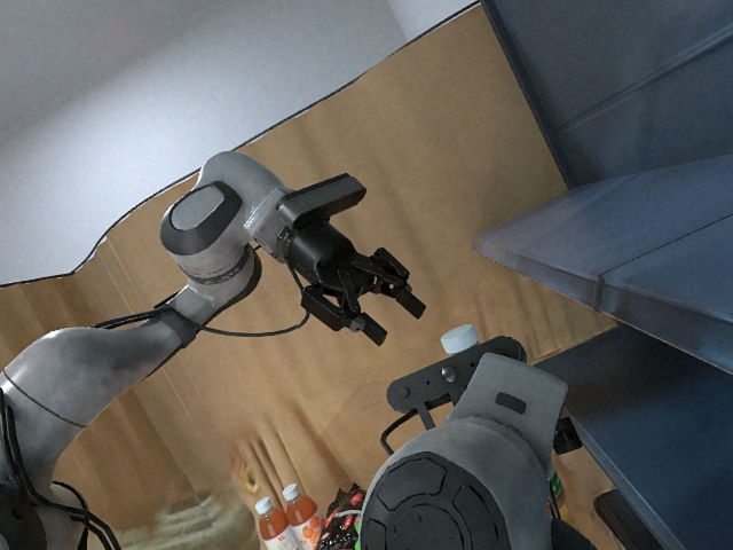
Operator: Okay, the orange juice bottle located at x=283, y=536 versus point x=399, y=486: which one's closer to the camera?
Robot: point x=399, y=486
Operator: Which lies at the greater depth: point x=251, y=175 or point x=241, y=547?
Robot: point x=241, y=547
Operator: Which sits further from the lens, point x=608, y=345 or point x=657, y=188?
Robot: point x=608, y=345
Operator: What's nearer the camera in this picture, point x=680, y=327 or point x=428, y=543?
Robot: point x=428, y=543
